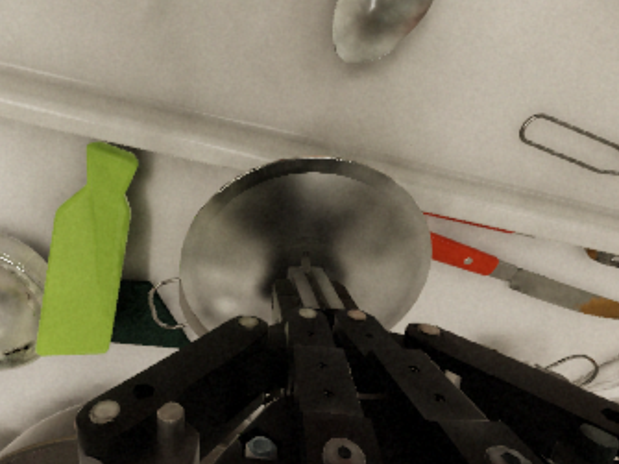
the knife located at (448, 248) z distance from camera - 274 millimetres.
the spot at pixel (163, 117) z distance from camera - 189 millimetres.
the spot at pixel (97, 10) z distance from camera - 170 millimetres.
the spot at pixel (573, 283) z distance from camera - 319 millimetres.
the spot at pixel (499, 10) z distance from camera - 216 millimetres.
